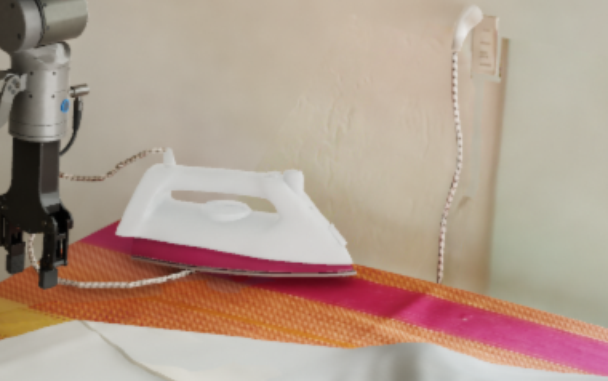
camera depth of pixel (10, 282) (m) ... 3.14
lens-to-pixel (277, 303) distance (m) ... 3.12
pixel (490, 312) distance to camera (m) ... 3.12
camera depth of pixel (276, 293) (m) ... 3.15
